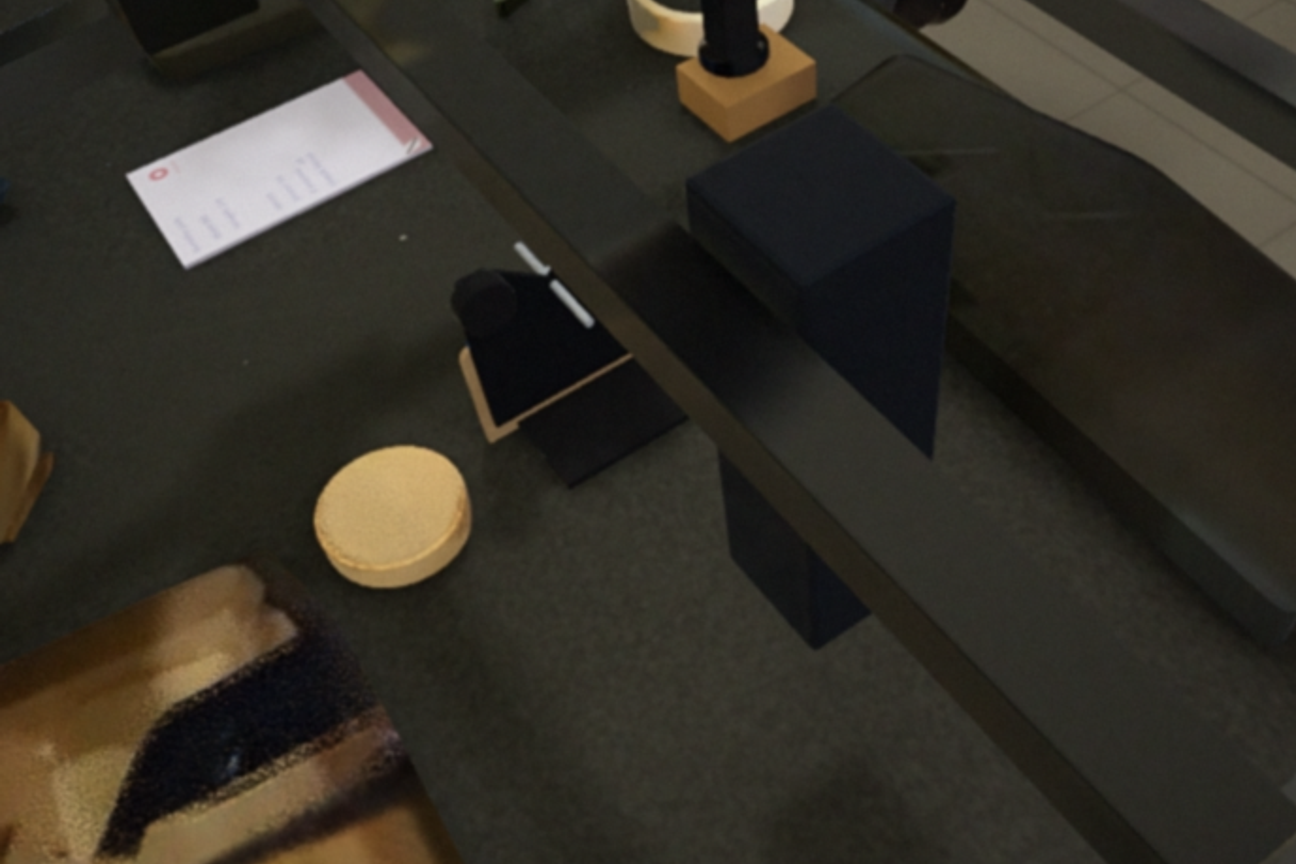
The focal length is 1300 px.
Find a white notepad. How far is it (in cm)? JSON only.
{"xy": [198, 204], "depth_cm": 66.8}
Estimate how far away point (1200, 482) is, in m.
0.496
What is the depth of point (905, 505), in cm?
25.1
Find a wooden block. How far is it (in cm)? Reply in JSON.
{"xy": [697, 87], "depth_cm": 66.7}
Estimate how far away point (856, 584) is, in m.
0.259
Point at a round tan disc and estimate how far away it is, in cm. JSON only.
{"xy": [407, 496], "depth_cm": 53.3}
